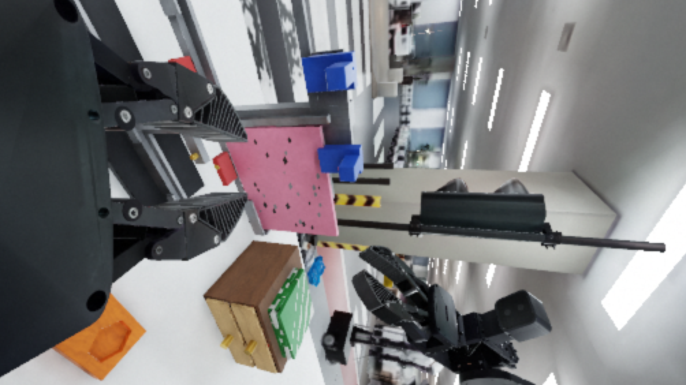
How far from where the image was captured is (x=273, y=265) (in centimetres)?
53.9

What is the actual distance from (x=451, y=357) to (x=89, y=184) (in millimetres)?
503

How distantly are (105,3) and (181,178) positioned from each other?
0.228 metres

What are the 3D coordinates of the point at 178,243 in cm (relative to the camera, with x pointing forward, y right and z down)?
(11.4, -7.5, 2.4)

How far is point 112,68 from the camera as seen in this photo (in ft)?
0.288

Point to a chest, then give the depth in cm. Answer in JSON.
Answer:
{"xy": [258, 272], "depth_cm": 52.4}

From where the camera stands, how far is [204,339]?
0.484 m

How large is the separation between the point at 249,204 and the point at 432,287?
293 millimetres

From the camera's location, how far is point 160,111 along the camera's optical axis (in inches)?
4.09

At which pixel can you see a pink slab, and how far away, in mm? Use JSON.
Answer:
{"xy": [290, 204], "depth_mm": 332}

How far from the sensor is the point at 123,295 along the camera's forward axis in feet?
1.128

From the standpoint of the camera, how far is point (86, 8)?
0.972 feet

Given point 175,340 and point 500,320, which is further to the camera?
point 175,340

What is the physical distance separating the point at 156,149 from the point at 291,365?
96.3 centimetres

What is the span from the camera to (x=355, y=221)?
72.27 inches

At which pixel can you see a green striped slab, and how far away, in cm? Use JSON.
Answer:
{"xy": [295, 311], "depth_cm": 53.2}

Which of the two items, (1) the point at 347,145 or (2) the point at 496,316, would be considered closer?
(1) the point at 347,145

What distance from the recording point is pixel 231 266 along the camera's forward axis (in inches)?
21.47

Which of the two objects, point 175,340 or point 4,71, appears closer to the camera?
point 4,71

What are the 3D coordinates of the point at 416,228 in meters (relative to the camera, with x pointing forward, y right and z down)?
(1.714, 0.480, 0.252)
